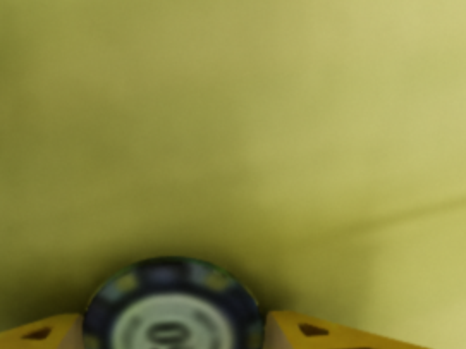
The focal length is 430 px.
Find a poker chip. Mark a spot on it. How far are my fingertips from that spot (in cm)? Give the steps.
Where the fingertips would meet: pixel (173, 331), depth: about 9.3 cm
Poker chip: pixel (205, 329), depth: about 9.0 cm
Forward = object depth - fingertip depth = 9.0 - 9.3 = -0.3 cm
Right of the fingertips: about 0.7 cm
Down from the fingertips: about -0.1 cm
Straight-line distance = sqrt(forward^2 + right^2 + down^2) = sqrt((-0.3)^2 + 0.7^2 + (-0.1)^2) = 0.8 cm
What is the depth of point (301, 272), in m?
0.089
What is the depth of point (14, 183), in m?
0.080
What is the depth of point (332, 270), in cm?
8.9
